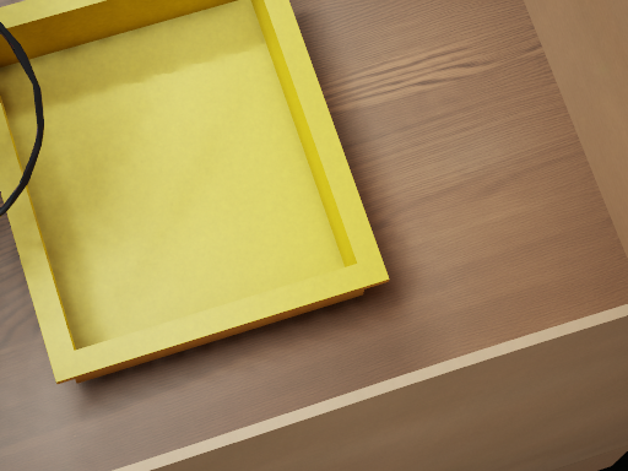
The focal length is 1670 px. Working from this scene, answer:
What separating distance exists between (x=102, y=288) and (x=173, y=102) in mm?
194

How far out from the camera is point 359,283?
57.13 inches

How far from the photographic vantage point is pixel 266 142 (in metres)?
1.571

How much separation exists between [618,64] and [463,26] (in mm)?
232

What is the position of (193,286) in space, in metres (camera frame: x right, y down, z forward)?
(-0.110, 0.046, 1.524)

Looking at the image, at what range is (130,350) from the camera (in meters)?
1.425

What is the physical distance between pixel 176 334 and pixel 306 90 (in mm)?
254

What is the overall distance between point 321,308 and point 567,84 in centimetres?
31.6

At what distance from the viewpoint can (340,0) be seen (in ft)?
5.330

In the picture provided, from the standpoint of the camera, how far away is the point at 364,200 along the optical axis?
5.121ft

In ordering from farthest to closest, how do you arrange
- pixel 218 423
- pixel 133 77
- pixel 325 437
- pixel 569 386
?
pixel 133 77 → pixel 218 423 → pixel 569 386 → pixel 325 437

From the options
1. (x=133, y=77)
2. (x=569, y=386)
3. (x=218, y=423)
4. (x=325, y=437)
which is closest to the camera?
(x=325, y=437)

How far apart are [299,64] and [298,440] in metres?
0.768

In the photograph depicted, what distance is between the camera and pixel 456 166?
1.575 m

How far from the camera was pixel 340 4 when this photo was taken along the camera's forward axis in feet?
5.326

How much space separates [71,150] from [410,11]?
0.353m

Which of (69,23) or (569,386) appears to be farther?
(69,23)

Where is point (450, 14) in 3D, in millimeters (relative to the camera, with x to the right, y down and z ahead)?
(133, -215, 1624)

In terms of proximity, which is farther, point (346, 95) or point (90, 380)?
point (346, 95)

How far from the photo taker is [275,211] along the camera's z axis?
154.9cm

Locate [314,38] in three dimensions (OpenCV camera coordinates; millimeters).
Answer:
(1, -190, 1611)

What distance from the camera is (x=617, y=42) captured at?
55.71 inches

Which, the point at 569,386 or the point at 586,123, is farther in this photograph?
the point at 586,123
